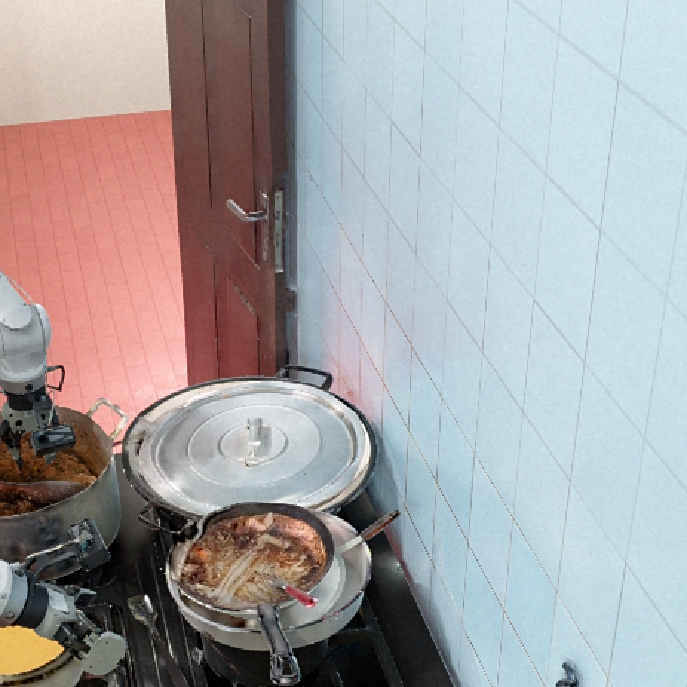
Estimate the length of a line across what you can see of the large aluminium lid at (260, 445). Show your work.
Real span ≈ 39.4 cm
Opposite edges: (139, 454), (369, 438)
Apparent span = sqrt((369 - 139)^2 + (454 - 438)^2) = 231 px
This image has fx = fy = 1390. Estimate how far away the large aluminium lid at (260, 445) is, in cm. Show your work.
Distance = focal length * real span / apparent span = 1390 * 39.4 / 231 = 237.1 cm
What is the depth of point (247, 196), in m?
2.983
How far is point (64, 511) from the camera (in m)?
2.193
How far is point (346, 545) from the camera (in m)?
2.074
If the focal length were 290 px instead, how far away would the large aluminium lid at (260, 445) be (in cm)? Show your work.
Distance = focal length * real span / apparent span = 290 * 39.4 / 231 = 49.5 cm
